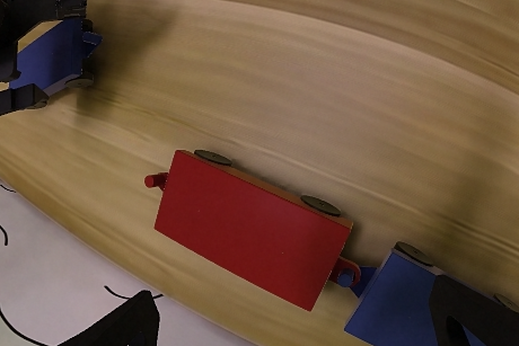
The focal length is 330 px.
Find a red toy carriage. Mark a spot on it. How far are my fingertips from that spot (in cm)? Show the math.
Where the fingertips would meet: pixel (294, 301), depth ≈ 10.8 cm
Red toy carriage: pixel (235, 227), depth ≈ 24.9 cm
Ahead = object depth − fingertip depth = 24.9 − 10.8 = 14.1 cm
Right of the fingertips ≈ -3.9 cm
Down from the fingertips ≈ -1.4 cm
Straight-line distance = √(ahead² + right² + down²) = √(14.1² + (-3.9)² + (-1.4)²) = 14.7 cm
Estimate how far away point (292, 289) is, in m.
0.243
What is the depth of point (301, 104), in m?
0.266
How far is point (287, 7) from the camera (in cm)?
25.6
